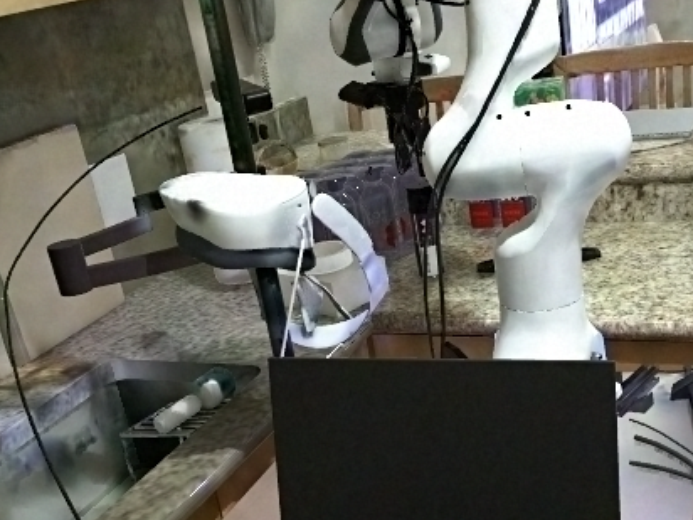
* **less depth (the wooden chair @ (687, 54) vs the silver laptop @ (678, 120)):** silver laptop
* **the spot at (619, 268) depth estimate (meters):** 1.71
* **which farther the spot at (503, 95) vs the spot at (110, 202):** spot at (110, 202)
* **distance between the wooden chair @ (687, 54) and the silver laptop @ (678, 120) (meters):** 0.57
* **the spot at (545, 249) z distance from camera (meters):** 1.19
